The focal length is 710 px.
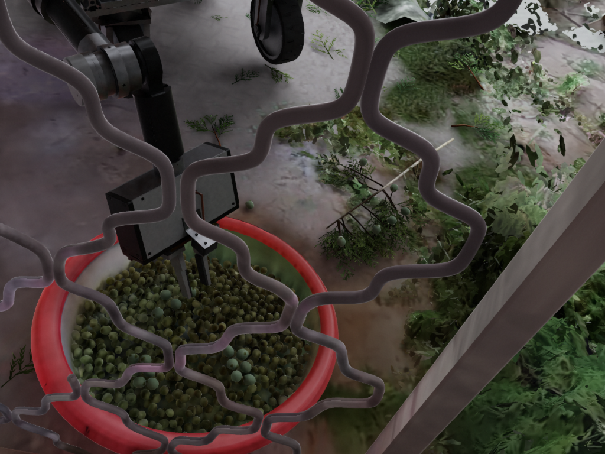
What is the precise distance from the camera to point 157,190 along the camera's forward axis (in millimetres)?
791

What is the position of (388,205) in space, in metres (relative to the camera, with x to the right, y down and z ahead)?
(0.147, -0.037, 1.211)

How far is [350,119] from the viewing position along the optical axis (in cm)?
139.2

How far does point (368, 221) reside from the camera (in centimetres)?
118.0

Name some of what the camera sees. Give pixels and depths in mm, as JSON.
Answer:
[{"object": "metal gate", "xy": [361, 75], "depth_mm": 294}, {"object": "green branch", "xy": [353, 188], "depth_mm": 1260}]

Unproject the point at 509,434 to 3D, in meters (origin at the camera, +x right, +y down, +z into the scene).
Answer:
(0.252, 0.252, 0.860)

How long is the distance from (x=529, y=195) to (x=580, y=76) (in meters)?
0.454

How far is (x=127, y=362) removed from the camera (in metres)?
0.868

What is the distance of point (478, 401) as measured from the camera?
0.930 metres

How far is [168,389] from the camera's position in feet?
2.826

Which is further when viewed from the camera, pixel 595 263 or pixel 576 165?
pixel 576 165

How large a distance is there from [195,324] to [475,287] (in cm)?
44.6

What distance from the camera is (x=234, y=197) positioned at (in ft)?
2.911

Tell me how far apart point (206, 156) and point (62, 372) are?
299 mm

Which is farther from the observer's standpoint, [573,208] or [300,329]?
[300,329]

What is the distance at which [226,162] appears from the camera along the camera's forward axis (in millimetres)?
351

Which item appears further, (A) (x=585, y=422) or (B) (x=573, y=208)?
(A) (x=585, y=422)

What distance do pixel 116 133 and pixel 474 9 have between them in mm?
1304
